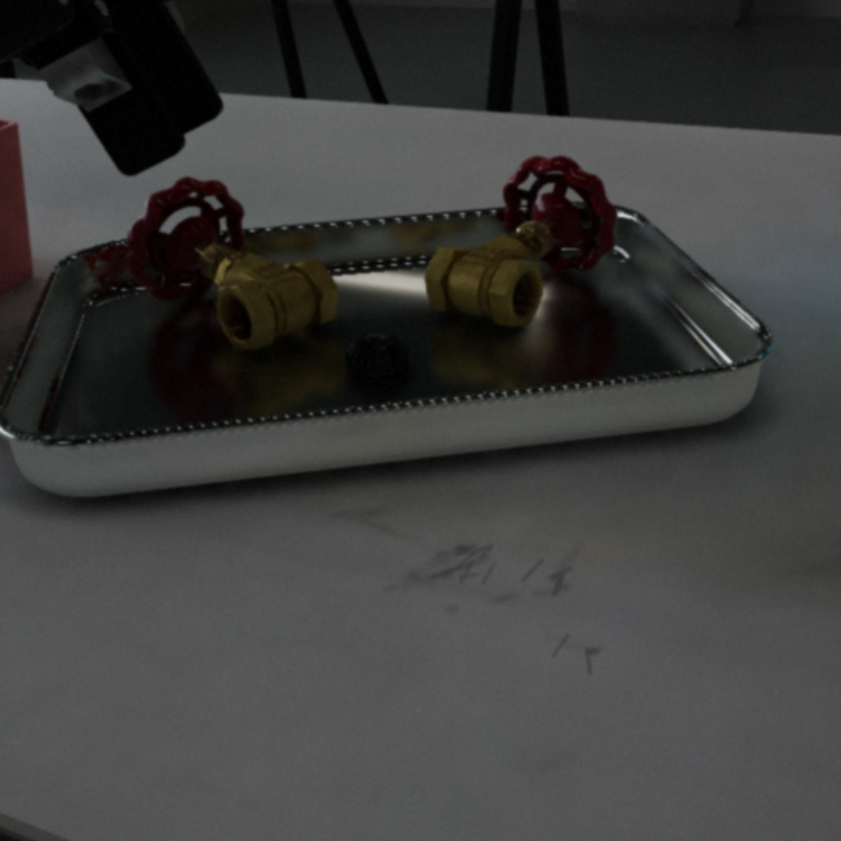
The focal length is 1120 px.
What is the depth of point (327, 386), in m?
0.363
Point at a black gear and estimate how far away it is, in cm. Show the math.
Pixel: (381, 361)
Endpoints: (345, 354), (409, 354)
Size in the image = 409 − 345 = 64 px
Actual size ≈ 2.1 cm
Distance from the camera = focal length × actual size / size in the image = 1120 × 2.1 / 64 = 36.8 cm
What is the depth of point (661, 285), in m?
0.427
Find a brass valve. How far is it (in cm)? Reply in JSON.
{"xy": [253, 298], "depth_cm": 37.7}
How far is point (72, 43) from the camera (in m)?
0.302
